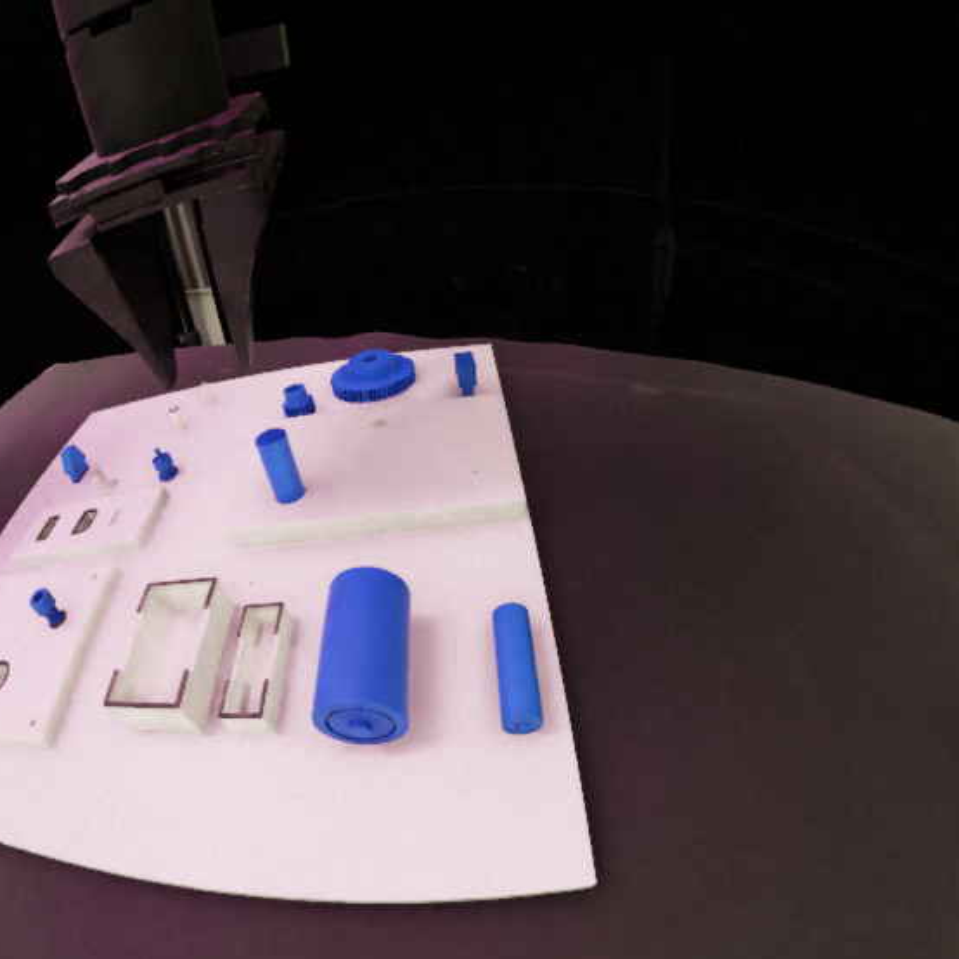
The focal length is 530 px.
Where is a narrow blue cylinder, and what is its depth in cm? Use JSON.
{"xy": [518, 651], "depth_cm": 18.7}
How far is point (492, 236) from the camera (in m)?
0.730
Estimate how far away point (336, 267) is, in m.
0.781
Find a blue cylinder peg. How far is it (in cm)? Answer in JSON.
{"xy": [279, 447], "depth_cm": 23.7}
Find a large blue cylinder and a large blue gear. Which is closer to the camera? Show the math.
Large blue cylinder: at (376, 696), depth ~ 16.0 cm
Large blue gear: at (376, 367), depth ~ 34.9 cm
Comparison: 16.0 < 34.9
Closer: large blue cylinder
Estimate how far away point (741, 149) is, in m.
0.561
